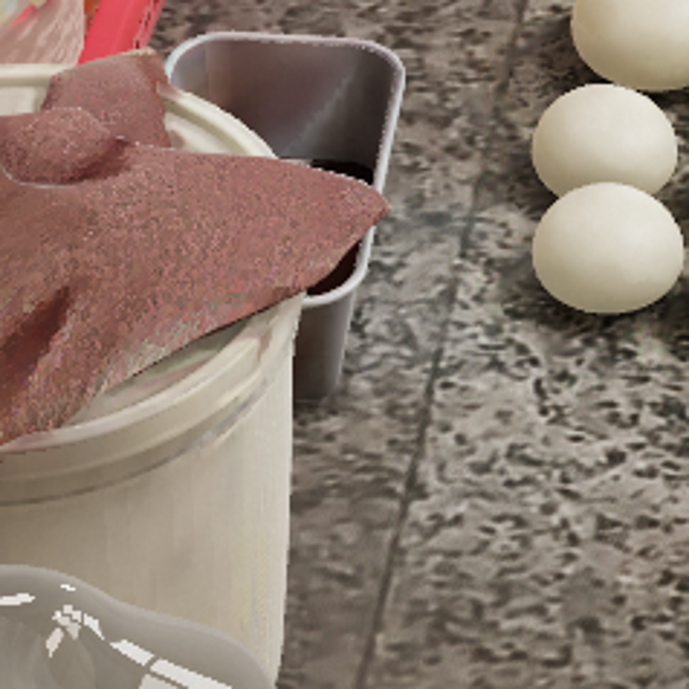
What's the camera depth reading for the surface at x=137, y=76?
1.54 m.
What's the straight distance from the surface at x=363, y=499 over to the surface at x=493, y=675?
0.10 m.
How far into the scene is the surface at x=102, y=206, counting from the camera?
1.45 m.
